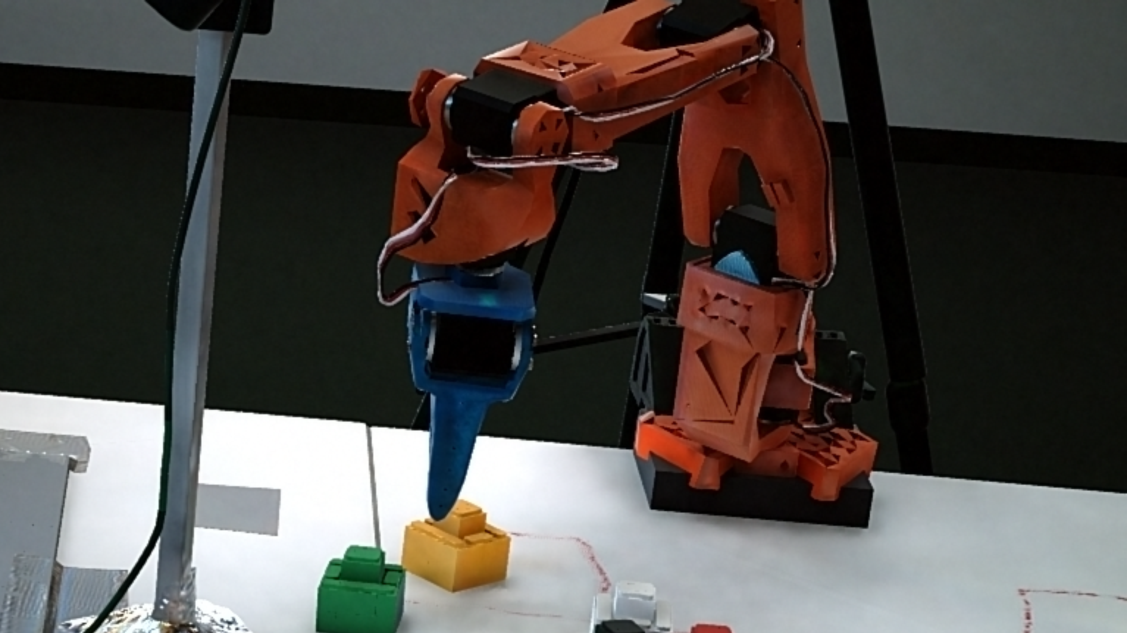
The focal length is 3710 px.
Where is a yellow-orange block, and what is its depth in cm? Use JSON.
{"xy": [445, 557], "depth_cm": 154.9}
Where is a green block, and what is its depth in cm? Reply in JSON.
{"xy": [368, 610], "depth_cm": 149.0}
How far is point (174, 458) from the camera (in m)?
1.432
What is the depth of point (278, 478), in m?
1.664
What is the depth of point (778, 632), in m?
1.546
